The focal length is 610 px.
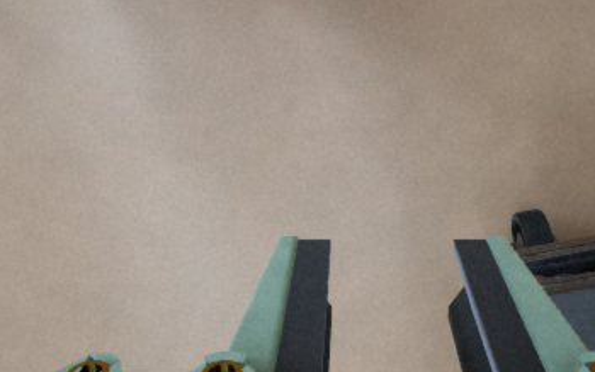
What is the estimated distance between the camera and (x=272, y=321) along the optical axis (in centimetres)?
10.9

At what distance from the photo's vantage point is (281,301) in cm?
11.6

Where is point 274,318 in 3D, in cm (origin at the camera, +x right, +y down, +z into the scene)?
(-0.4, 2.4, 11.0)

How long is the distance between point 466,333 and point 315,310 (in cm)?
3.8

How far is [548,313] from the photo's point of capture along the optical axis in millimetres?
107

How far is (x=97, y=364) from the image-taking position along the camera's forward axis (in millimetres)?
92

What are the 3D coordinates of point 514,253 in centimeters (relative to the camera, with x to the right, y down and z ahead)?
(4.7, 1.5, 12.9)

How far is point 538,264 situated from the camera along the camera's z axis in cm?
84.9

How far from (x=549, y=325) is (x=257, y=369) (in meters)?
0.052

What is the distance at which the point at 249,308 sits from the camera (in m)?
0.114

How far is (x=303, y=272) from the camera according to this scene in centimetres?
12.8

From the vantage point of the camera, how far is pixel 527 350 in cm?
9.9

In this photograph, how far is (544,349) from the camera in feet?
0.321

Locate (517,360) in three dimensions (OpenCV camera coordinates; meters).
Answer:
(0.036, 0.029, 0.097)
